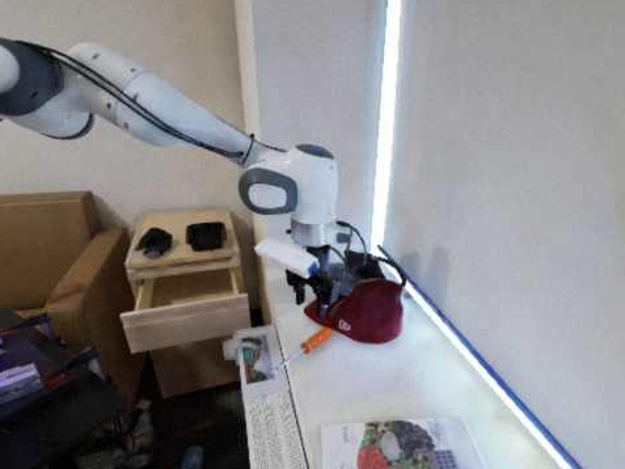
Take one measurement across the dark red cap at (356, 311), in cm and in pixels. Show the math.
True size ~ 26.2 cm
Opposite edges: (304, 311), (403, 311)
Size in the image = 403 - 304 = 99 px
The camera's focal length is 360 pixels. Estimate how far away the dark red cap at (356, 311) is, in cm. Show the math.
Distance from the camera = focal length * true size / size in the image = 360 * 26.2 / 99 = 95.3 cm
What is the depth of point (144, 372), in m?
1.807
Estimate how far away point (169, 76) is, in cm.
153.2
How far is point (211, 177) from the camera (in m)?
1.764
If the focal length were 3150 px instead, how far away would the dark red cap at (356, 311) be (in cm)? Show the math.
Distance from the camera = focal length * true size / size in the image = 3150 * 26.2 / 99 = 833.6 cm
